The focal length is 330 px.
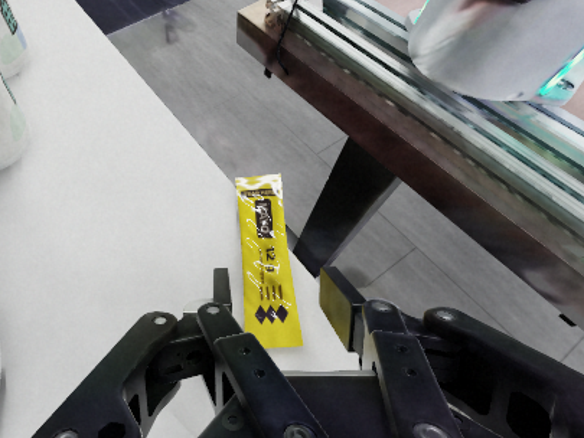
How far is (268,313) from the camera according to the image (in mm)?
191

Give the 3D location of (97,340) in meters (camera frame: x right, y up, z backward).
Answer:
(-0.113, -0.069, -0.165)

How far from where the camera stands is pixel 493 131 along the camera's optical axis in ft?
1.360

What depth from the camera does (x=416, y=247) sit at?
1249mm

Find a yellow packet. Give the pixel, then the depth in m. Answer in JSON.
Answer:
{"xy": [274, 278], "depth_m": 0.198}

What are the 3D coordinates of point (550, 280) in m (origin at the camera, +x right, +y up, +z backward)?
(0.239, -0.060, -0.428)

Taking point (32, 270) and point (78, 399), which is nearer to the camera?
point (78, 399)

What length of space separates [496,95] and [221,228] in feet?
1.063

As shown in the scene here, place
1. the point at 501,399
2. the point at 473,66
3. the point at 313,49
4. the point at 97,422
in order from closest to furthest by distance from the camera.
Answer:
the point at 97,422
the point at 501,399
the point at 473,66
the point at 313,49

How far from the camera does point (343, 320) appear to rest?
14.5 centimetres

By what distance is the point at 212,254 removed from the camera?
0.204m

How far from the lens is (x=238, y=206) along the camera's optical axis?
8.59 inches

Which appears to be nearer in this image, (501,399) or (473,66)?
(501,399)

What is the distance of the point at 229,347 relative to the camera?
9.1 cm

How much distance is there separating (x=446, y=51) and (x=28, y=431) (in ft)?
1.499

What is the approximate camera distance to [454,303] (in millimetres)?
1185

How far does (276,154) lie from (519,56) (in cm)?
100.2

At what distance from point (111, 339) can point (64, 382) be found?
0.103 ft
